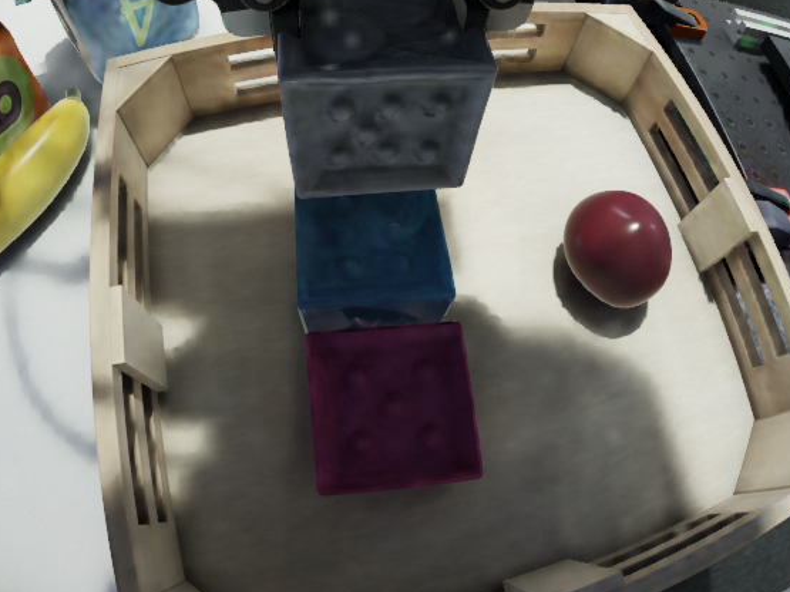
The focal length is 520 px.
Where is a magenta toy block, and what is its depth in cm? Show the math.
Pixel: (387, 437)
Edges: (386, 326), (400, 489)
Apparent span = sqrt((400 - 386)^2 + (489 - 326)^2) = 164 px
Actual span: about 5.3 cm
Depth = focal length * actual span / apparent span = 520 * 5.3 / 164 = 16.8 cm
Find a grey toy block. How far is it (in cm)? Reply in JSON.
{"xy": [392, 23], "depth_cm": 12.6}
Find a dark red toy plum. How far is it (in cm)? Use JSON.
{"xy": [612, 232], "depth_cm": 19.7}
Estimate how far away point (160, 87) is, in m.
0.233
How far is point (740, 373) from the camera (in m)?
0.216
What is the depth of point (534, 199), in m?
0.253
